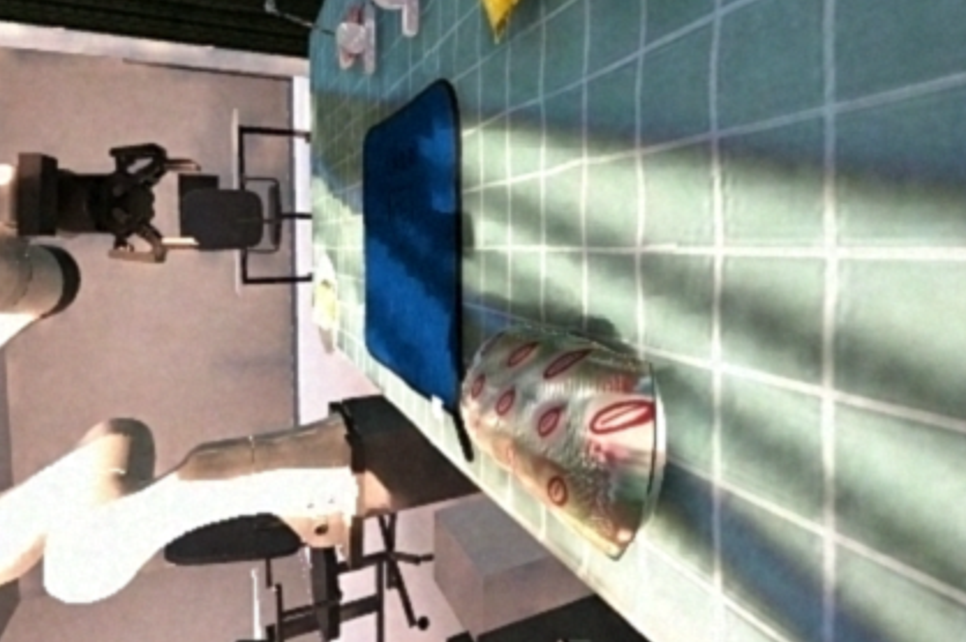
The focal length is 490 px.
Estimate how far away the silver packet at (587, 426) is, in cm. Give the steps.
Physical size ≈ 12.8 cm
Edges: (487, 341), (660, 489)
Size in pixels = √((660 − 487)² + (489 − 341)²) = 228 px
Distance from the camera = focal length × physical size / size in pixels = 490 × 12.8 / 228 = 27.5 cm
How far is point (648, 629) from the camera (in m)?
0.236
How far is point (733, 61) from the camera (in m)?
0.190
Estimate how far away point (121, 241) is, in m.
0.605
